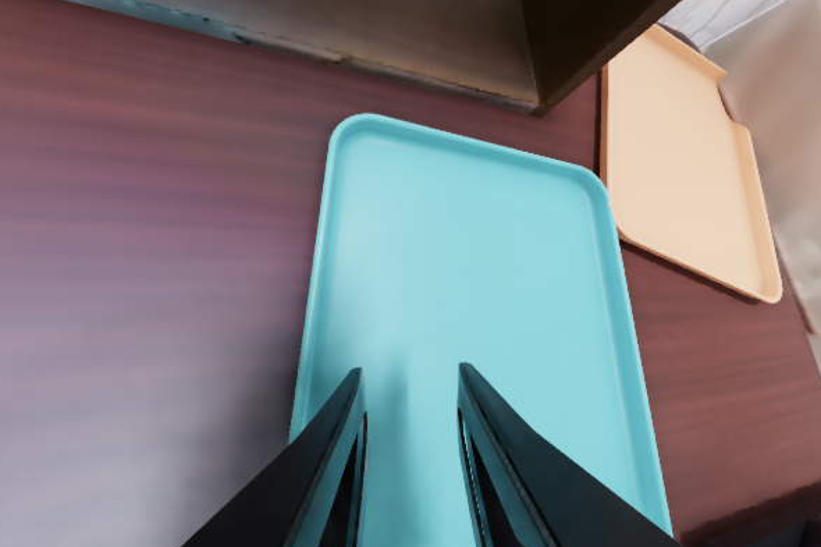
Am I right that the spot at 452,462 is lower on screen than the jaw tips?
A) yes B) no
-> A) yes
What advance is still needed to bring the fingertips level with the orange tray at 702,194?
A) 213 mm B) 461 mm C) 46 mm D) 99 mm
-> A) 213 mm
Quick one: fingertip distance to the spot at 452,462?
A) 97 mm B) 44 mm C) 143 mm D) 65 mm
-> A) 97 mm
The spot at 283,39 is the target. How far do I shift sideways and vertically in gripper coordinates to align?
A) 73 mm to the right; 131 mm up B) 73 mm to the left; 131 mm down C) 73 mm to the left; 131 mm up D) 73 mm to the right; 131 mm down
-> C) 73 mm to the left; 131 mm up
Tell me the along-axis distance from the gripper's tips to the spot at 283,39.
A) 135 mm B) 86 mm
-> A) 135 mm
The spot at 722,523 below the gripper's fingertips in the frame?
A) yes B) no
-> A) yes
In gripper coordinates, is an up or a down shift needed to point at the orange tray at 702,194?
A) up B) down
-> A) up
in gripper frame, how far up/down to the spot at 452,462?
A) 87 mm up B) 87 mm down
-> B) 87 mm down
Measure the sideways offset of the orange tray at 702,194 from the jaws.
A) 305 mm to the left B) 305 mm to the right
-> B) 305 mm to the right
